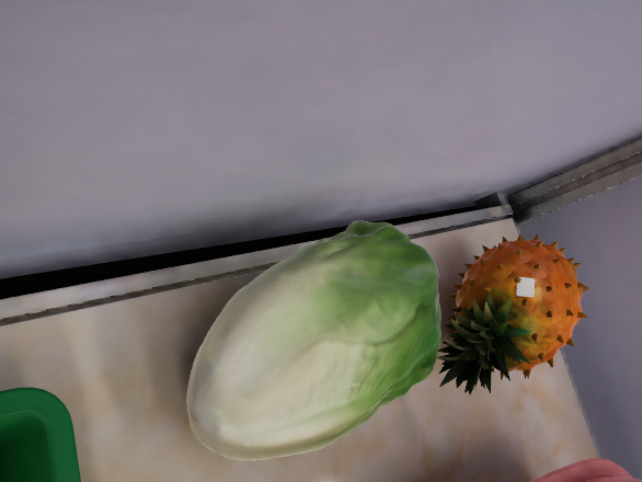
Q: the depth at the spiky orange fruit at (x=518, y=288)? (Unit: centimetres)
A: 52.1
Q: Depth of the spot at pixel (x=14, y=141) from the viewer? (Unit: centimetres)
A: 24.6
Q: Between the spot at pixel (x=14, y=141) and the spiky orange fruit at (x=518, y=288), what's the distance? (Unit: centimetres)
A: 37.5
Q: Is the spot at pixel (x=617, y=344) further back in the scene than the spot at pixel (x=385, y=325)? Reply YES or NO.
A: YES
